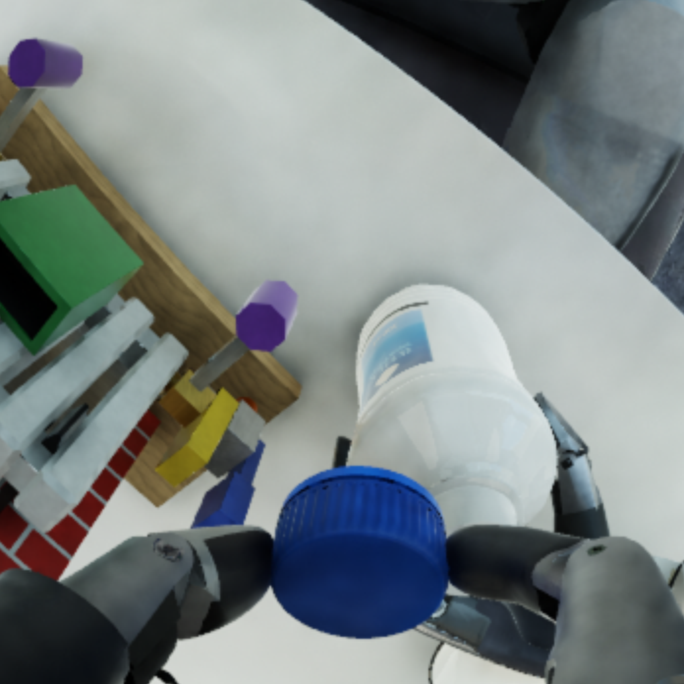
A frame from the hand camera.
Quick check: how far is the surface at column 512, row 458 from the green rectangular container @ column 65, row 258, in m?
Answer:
0.145 metres
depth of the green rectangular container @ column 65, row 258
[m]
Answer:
0.157 metres
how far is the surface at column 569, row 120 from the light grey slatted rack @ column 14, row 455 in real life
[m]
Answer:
0.276 metres
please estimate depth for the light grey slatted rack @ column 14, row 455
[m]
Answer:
0.133 metres
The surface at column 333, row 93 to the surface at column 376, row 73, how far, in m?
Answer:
0.020 metres
